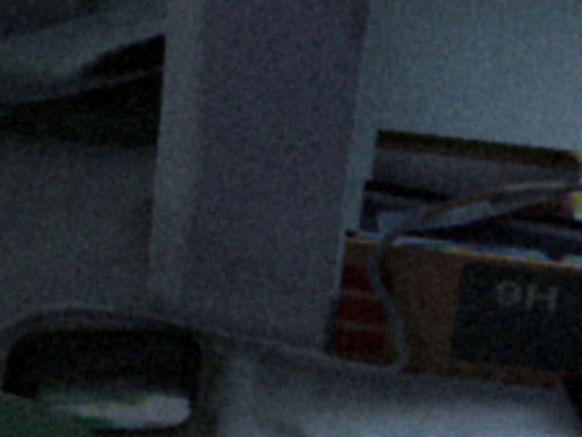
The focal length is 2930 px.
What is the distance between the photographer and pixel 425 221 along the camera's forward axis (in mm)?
1427

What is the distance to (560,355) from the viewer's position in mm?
1469

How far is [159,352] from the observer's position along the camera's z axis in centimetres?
147.7

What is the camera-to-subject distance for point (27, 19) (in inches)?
59.68

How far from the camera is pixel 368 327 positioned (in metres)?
1.47

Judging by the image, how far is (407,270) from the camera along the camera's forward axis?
56.56 inches
